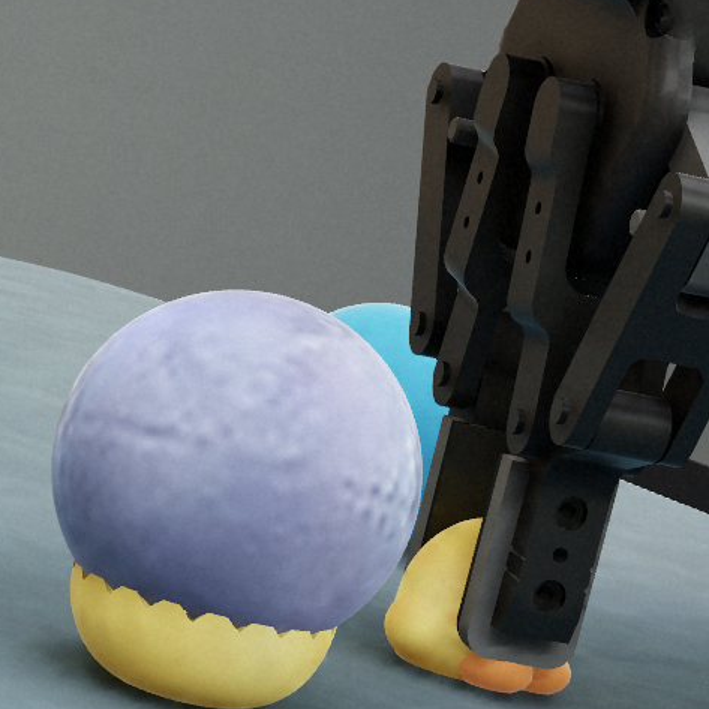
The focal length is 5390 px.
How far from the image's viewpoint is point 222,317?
2.991ft

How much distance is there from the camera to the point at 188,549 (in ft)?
2.955

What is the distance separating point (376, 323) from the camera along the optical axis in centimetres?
111.5

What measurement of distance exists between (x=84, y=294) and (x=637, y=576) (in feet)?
0.863

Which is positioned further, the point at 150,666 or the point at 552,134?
the point at 552,134

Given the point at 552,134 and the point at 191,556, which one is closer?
the point at 191,556

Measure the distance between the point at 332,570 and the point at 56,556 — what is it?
0.133 m

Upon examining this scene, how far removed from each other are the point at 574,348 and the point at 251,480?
0.141 m

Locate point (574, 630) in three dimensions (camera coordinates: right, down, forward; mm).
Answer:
(41, 51, 1001)

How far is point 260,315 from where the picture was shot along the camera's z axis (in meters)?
0.912

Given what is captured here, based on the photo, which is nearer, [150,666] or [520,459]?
[150,666]

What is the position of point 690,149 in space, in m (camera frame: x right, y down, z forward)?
(0.060, -0.036, 0.957)

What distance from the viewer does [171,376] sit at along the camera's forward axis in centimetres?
90.4

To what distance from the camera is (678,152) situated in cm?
96.2

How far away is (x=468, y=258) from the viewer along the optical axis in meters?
1.010

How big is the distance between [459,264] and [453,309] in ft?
0.048

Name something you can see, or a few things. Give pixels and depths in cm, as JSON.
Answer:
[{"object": "purple ball", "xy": [210, 451], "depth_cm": 89.7}, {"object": "yellow stand", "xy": [191, 673], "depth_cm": 91.2}, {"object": "duck", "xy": [423, 622], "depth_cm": 100.1}]

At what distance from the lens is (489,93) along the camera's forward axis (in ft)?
3.310
